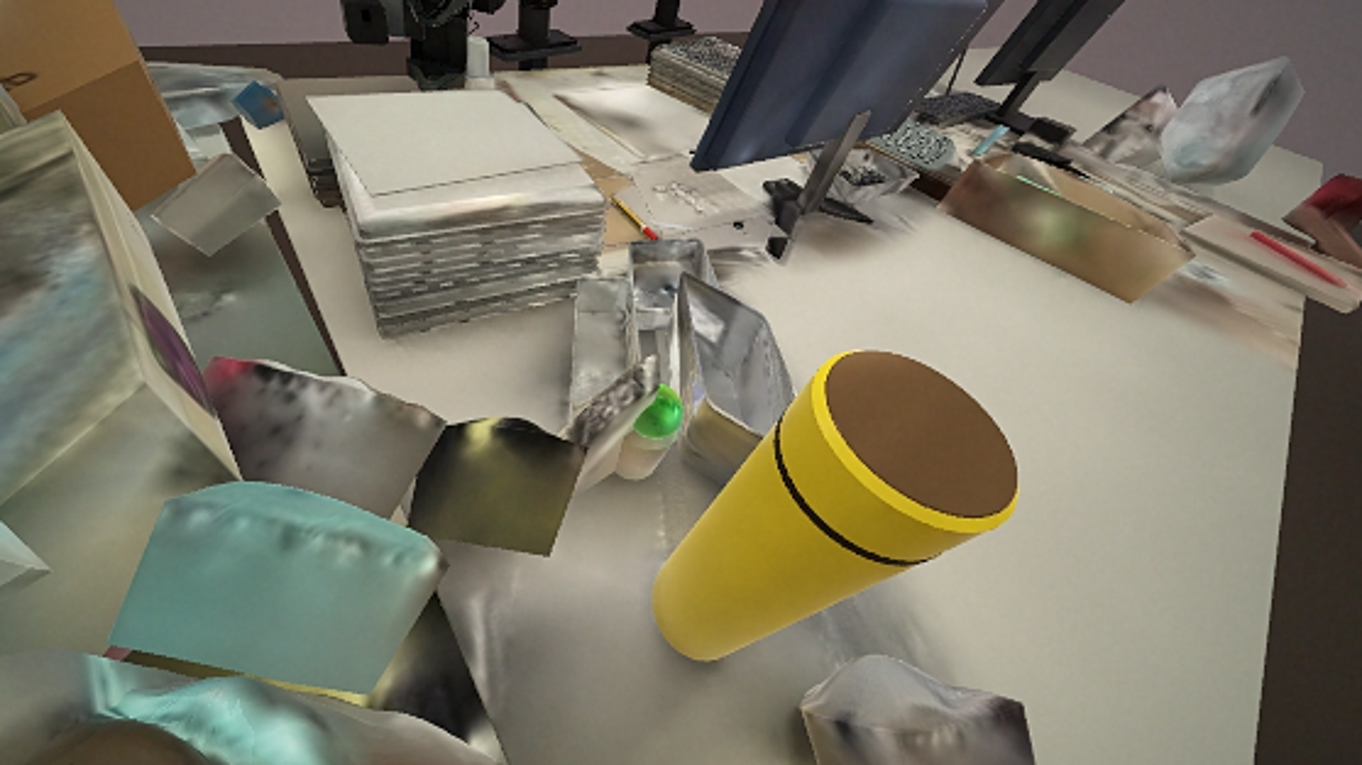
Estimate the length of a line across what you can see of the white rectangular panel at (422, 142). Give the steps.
Actual size ≈ 19.8 cm
Opposite edges: (337, 146), (559, 138)
Size in the image = √((559 − 337)² + (146 − 138)²) = 222 px
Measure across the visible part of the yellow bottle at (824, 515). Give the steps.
Actual size ≈ 6.2 cm
Opposite edges: (780, 420), (859, 590)
Size in the image = √((859 − 780)² + (590 − 420)²) = 187 px
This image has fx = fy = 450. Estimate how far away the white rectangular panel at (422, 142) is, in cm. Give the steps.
Depth = focal length × actual size / size in the image = 450 × 19.8 / 222 = 40.1 cm
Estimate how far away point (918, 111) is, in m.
1.095
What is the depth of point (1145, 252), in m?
0.632
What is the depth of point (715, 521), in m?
0.201
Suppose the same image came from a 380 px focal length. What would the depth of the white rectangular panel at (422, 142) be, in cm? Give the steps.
Depth = focal length × actual size / size in the image = 380 × 19.8 / 222 = 33.9 cm
